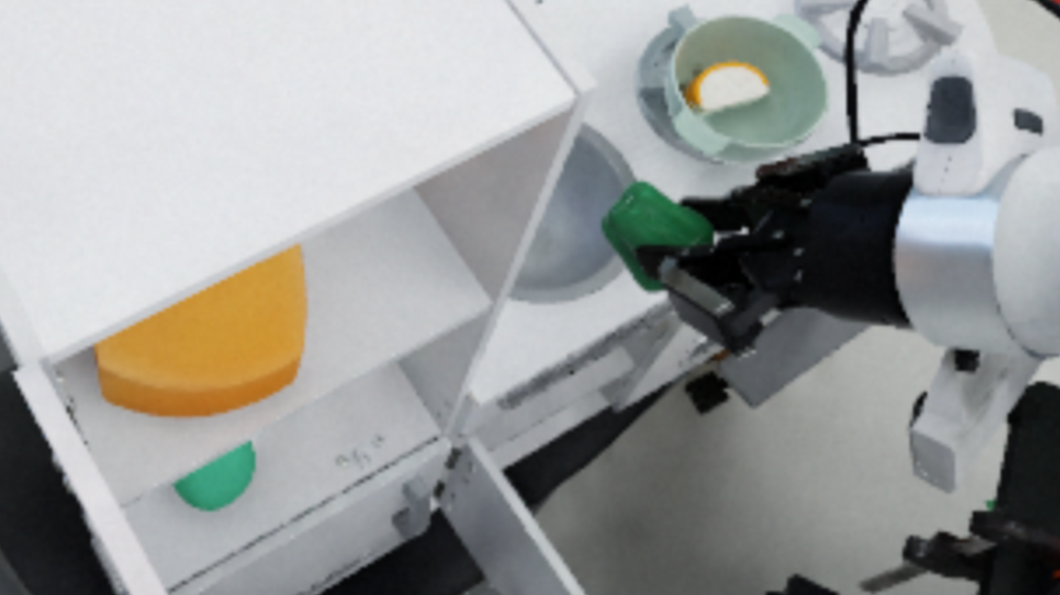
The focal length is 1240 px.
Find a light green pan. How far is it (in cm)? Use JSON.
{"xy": [781, 43], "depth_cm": 93.6}
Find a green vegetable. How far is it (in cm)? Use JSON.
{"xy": [627, 215], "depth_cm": 69.3}
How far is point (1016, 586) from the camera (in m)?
0.966
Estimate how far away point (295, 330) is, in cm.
64.4
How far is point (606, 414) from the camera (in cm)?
130.6
